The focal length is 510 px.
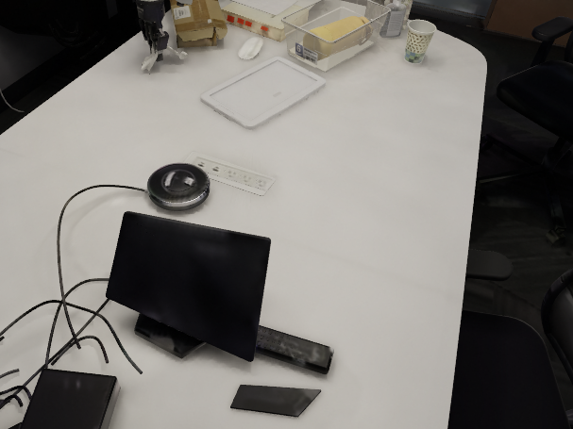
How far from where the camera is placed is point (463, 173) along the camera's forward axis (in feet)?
4.199

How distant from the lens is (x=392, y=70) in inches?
63.03

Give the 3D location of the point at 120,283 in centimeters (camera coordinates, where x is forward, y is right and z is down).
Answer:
(87.1, -28.4, 11.8)

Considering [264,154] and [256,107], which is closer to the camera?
[264,154]

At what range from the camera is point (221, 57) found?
1577 mm

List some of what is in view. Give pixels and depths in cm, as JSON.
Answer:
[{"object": "brown cardboard box", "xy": [189, 24], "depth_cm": 159.8}, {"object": "chair", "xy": [555, 89], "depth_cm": 195.9}, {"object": "black touch screen console", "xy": [206, 303], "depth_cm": 85.5}, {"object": "clear plastic bin", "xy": [298, 32], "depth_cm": 152.5}, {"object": "black round speakerphone", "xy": [175, 194], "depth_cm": 110.5}, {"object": "white flat panel", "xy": [269, 82], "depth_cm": 148.5}]

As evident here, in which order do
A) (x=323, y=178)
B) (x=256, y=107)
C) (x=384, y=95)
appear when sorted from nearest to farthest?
(x=323, y=178), (x=256, y=107), (x=384, y=95)

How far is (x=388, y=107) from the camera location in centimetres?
145.8

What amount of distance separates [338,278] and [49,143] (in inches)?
30.51

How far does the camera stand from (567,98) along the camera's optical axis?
75.43 inches

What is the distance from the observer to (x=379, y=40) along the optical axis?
68.21 inches

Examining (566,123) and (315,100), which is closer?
(315,100)

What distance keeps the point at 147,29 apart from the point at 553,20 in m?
1.599

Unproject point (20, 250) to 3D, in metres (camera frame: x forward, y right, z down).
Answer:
(1.014, -0.529, 0.071)

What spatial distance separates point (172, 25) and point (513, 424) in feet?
4.950

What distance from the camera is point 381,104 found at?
1466 millimetres

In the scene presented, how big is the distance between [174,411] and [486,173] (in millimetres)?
2018

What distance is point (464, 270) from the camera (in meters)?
1.062
